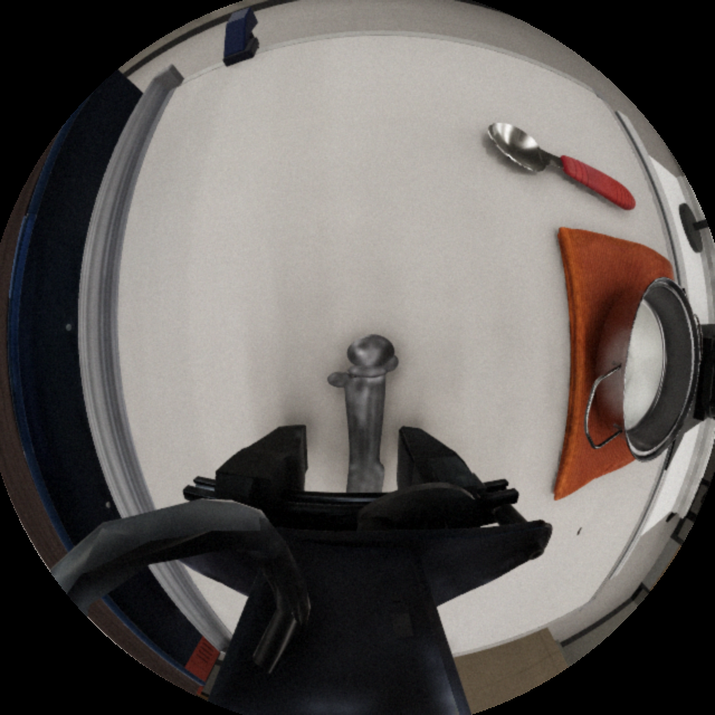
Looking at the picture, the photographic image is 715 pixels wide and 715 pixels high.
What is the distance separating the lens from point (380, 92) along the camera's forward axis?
3.91 inches

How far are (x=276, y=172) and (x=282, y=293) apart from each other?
0.226 feet

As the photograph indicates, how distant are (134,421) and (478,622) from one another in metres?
0.325

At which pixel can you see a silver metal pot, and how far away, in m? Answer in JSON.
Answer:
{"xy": [639, 388], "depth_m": 0.091}

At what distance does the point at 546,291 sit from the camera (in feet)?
0.343

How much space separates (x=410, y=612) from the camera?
23mm

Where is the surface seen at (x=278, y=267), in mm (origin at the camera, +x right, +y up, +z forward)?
(-37, 42, 111)

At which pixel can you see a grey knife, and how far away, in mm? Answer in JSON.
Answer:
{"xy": [374, 369], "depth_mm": 106}

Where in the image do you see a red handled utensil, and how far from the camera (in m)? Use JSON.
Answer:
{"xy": [525, 153], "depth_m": 0.095}

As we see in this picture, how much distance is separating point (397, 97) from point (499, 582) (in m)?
0.337

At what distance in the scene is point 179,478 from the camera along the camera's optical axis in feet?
0.409

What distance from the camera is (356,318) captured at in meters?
0.111

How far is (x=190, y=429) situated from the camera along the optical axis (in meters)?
0.121

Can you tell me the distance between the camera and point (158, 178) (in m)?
0.111

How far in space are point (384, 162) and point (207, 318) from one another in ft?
0.395

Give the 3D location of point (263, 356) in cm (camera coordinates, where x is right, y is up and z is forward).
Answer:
(-4.4, 0.0, 11.5)

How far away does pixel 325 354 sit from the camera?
0.372ft
